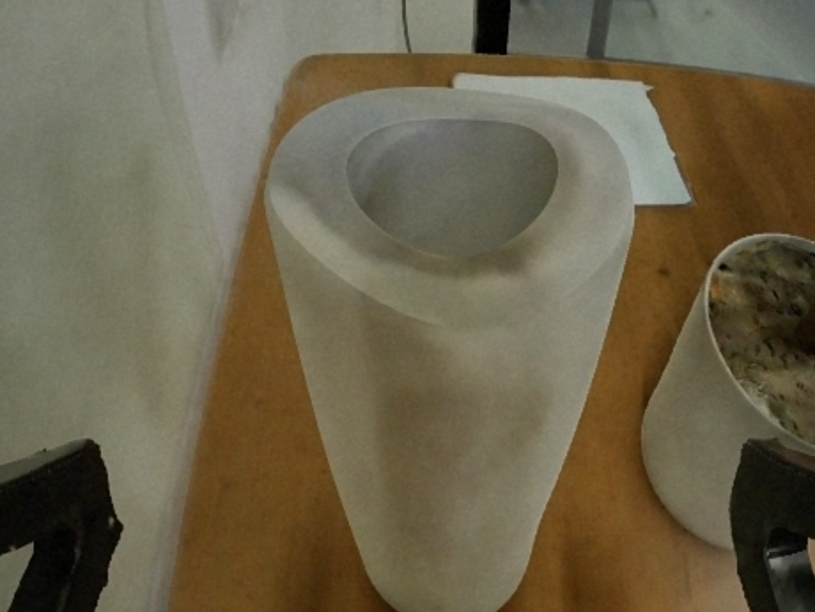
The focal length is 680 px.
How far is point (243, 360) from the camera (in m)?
0.350
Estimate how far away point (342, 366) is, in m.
0.133
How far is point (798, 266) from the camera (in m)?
0.258
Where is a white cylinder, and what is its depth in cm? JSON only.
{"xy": [473, 392], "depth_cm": 12.9}
